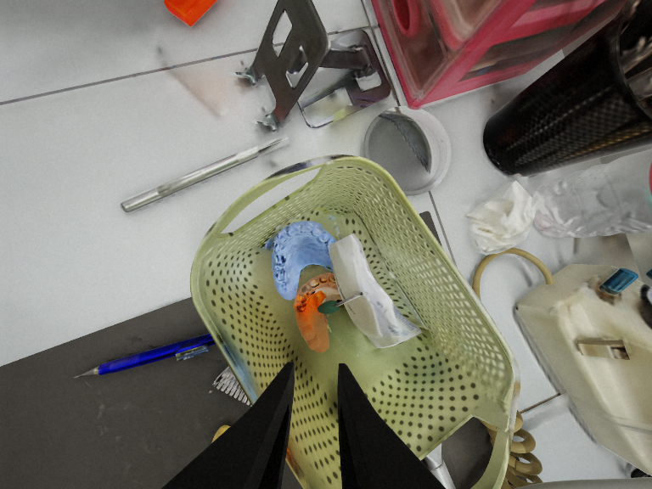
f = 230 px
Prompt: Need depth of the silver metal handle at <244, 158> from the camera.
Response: ~7.5 inches.

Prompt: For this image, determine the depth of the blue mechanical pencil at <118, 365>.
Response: ~6.7 inches.

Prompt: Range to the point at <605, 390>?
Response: ~7.3 inches.

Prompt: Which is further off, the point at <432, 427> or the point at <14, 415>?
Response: The point at <14, 415>.

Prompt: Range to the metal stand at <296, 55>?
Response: ~6.5 inches.

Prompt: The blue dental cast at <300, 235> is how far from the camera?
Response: ~6.8 inches.

